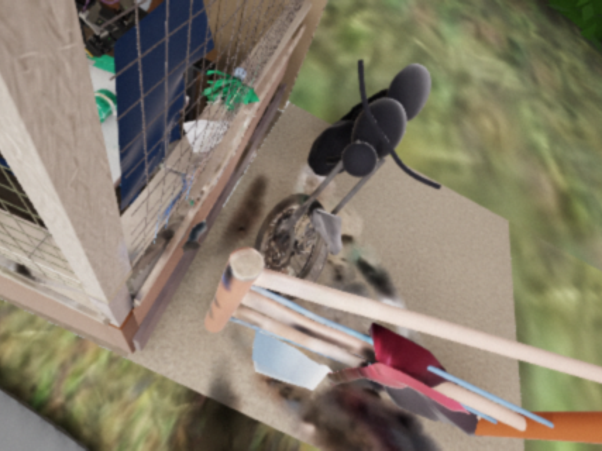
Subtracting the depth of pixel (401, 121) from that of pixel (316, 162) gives 0.29 metres.
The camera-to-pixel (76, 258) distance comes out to 0.56 metres.
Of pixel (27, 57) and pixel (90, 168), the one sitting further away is pixel (90, 168).
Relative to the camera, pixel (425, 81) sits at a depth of 2.01 metres.
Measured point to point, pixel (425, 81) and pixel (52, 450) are 2.60 metres apart.
